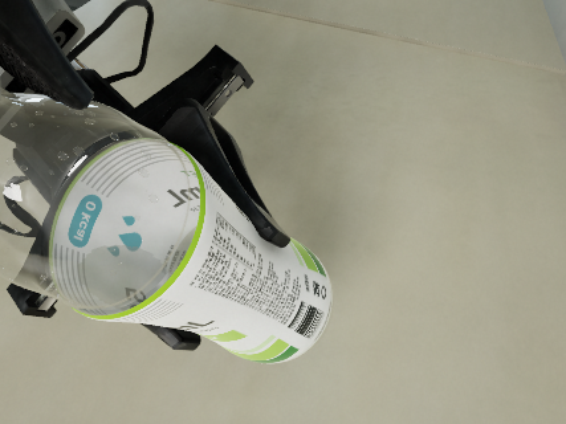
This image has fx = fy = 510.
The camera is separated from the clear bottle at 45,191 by 13.1 cm.
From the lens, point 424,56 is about 73.9 cm away.
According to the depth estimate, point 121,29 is 70.9 cm from the camera.
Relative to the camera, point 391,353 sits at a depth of 36.6 cm.
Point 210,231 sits 17.2 cm from the camera.
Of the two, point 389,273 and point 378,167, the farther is point 378,167.
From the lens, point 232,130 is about 55.2 cm away.
